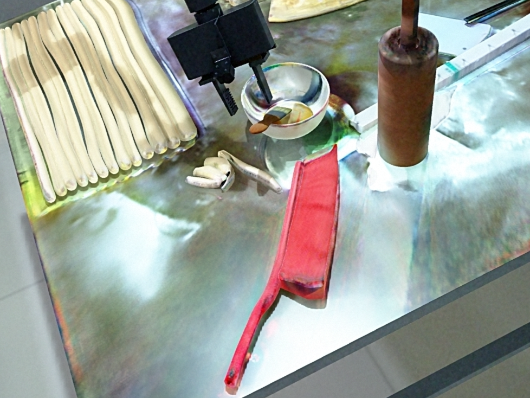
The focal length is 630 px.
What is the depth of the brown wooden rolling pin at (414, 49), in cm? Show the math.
Real size ≈ 7.9 cm
Opposite edges: (378, 49), (438, 50)
Size in the image = √((438 - 378)² + (50 - 49)²) = 60 px
Depth = focal length × real size / size in the image = 630 × 7.9 / 60 = 83.0 cm
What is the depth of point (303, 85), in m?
1.14
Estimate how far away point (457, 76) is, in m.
1.13
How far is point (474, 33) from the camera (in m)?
1.20
